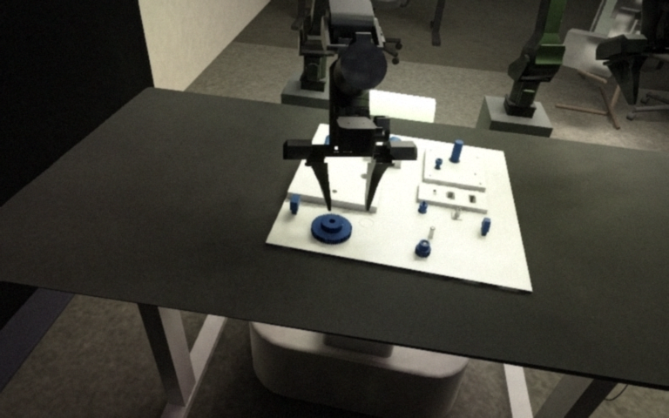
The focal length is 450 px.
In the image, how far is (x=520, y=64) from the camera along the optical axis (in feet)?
3.280

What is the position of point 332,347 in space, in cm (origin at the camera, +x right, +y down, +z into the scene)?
(-0.6, 36.9, 119.6)

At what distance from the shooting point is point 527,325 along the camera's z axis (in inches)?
22.98

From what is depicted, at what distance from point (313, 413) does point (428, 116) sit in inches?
36.54

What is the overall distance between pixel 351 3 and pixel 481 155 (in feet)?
1.410

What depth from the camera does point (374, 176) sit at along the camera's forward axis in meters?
0.638

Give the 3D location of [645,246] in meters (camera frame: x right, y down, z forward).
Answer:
(0.502, 0.060, 0.725)

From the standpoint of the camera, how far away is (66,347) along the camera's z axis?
4.828ft

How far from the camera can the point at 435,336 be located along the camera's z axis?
0.560 m

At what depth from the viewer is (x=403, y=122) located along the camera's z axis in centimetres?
100.2

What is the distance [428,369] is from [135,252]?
825 millimetres

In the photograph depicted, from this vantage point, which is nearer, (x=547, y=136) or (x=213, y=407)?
(x=547, y=136)

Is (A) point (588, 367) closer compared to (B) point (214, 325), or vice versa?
(A) point (588, 367)

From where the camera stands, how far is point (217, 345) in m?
1.515

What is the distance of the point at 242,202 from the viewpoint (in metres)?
0.742

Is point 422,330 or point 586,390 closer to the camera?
point 422,330

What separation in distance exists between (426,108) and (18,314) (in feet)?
4.914

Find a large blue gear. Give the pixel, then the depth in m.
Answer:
(326, 225), 0.669 m
